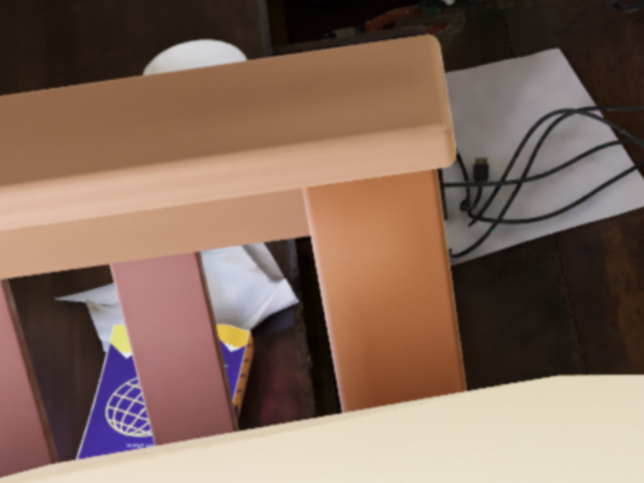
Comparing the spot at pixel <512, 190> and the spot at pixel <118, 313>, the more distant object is the spot at pixel <512, 190>.
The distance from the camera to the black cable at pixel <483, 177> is 8.3ft.
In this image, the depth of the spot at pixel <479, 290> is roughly 8.0ft.
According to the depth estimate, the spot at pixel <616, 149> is 8.4ft from the camera.
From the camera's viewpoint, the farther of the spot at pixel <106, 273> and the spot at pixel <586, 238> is the spot at pixel <586, 238>.
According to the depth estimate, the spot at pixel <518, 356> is 7.8ft from the camera.
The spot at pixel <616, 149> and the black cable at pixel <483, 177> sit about 0.4ft from each other.
